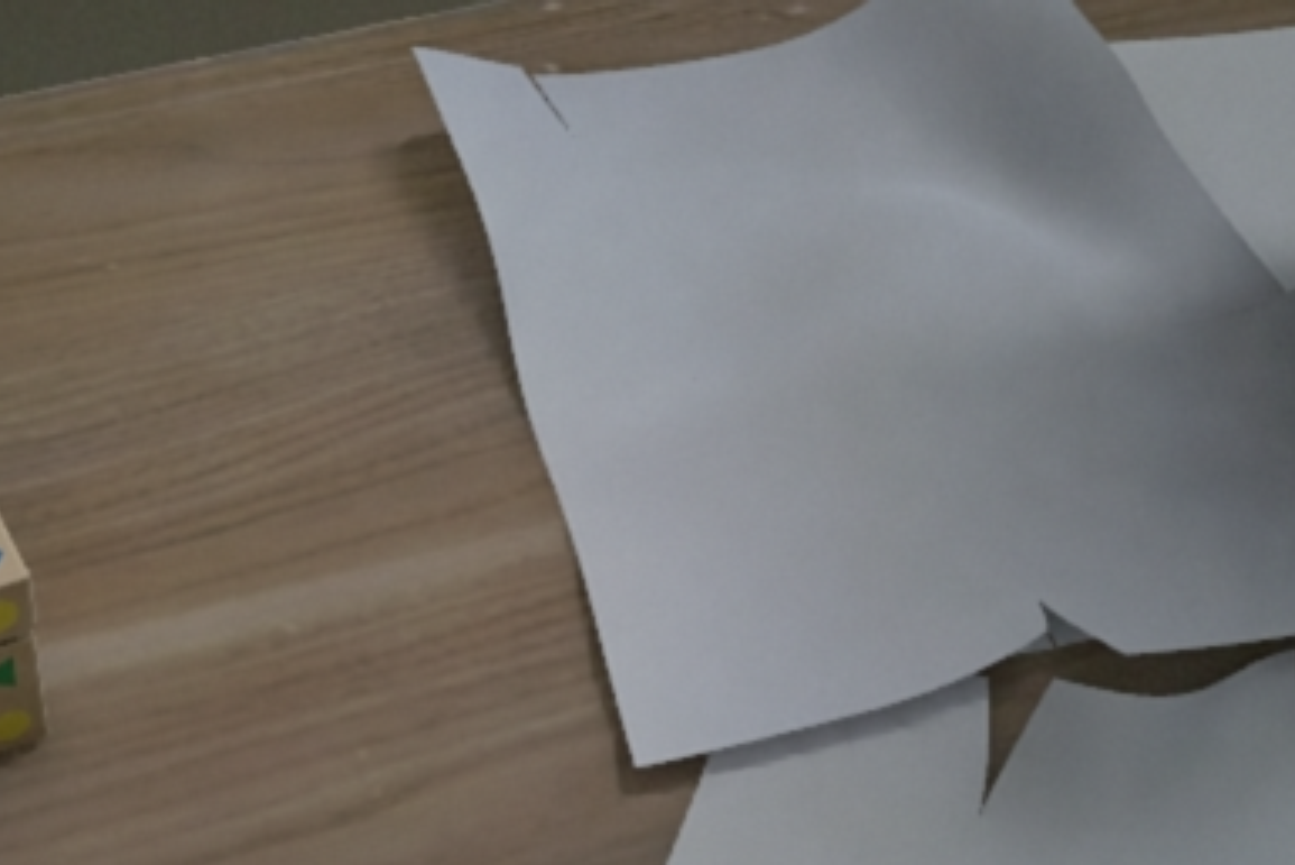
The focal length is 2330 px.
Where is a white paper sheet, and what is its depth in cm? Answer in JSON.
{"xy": [903, 324], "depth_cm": 61.5}
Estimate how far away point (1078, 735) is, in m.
0.516
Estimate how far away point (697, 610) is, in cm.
56.0
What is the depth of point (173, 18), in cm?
220.5
